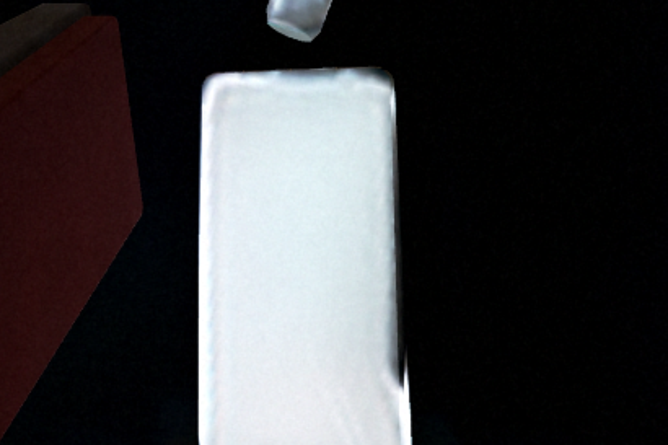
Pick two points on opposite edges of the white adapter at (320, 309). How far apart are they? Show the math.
Actual size ≈ 3.1 cm
Edge pixels: (200, 312), (403, 308)
Size in pixels = √((403 - 200)² + (312 - 308)²) = 203 px
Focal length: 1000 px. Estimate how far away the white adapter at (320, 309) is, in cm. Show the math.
Distance = focal length · actual size / size in pixels = 1000 · 3.1 / 203 = 15.3 cm
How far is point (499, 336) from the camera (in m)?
0.173
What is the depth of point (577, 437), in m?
0.170
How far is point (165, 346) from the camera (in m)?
0.175
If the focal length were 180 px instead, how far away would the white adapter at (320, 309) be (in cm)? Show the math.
Distance = focal length · actual size / size in pixels = 180 · 3.1 / 203 = 2.7 cm
